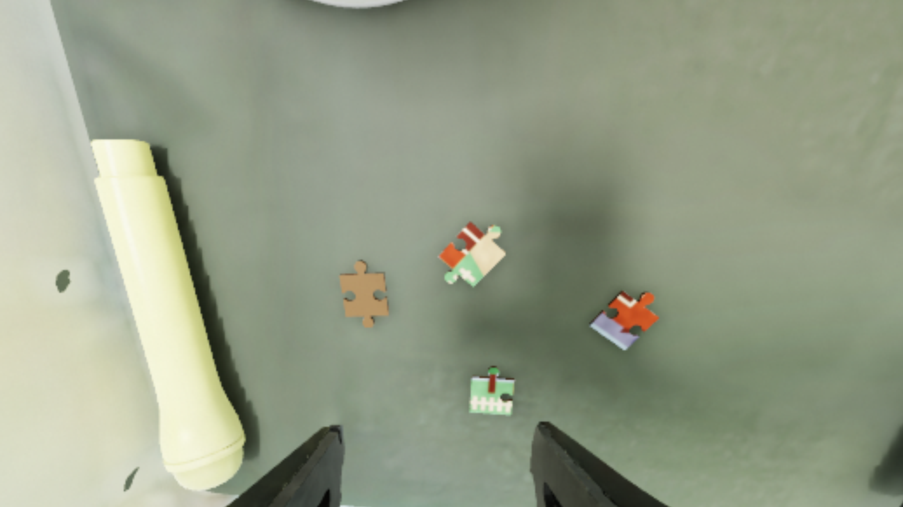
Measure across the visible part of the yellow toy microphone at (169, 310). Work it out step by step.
True span ≈ 23.5 cm
Endpoints: (127, 139), (213, 487)
Span in pixels = √((213 - 127)² + (487 - 139)²) = 358 px
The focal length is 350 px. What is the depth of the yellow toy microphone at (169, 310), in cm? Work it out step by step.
Distance = focal length · true span / span in pixels = 350 · 23.5 / 358 = 23.0 cm
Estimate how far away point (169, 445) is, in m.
0.232
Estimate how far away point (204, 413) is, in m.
0.238
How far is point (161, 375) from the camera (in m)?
0.224
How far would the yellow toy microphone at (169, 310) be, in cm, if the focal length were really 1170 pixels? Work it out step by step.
Distance = focal length · true span / span in pixels = 1170 · 23.5 / 358 = 76.8 cm
